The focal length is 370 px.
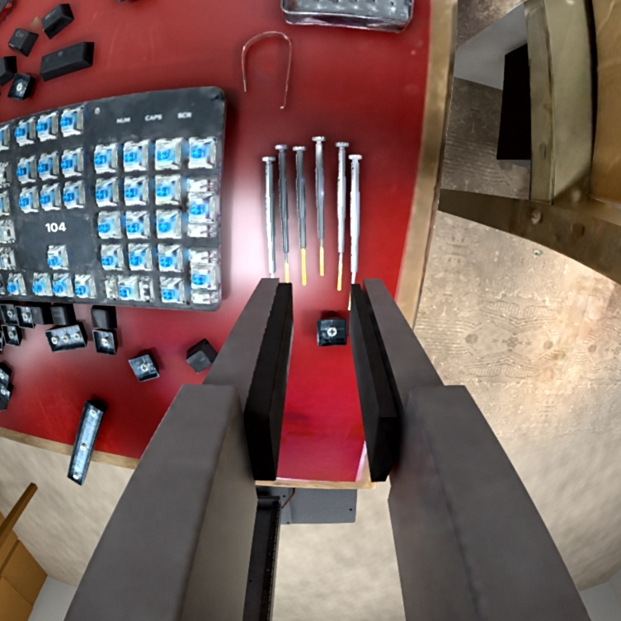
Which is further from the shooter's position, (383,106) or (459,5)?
(459,5)

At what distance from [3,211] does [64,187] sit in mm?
58

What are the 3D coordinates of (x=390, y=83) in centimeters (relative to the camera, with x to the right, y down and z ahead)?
(4.3, -12.7, 17.6)

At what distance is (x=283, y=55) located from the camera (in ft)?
0.562

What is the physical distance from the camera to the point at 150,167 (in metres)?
0.176

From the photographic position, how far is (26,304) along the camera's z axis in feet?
0.744

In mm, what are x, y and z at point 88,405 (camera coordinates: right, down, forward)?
(-178, 73, 251)

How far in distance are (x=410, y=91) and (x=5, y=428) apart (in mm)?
455

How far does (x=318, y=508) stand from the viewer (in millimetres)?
834

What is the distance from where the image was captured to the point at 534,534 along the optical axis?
2.0 centimetres

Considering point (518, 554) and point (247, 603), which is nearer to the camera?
point (518, 554)

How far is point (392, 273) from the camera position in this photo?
216 millimetres

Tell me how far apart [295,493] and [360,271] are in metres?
0.760

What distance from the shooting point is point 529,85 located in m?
0.477

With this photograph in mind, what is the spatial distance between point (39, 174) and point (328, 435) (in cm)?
26.4

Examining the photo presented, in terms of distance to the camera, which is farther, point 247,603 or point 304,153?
point 247,603

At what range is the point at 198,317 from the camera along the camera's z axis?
0.229 m

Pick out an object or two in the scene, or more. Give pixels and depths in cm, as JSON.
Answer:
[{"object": "precision screwdriver", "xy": [353, 205], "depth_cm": 19.7}, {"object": "upturned spacebar keycap", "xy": [83, 449], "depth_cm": 26.5}]
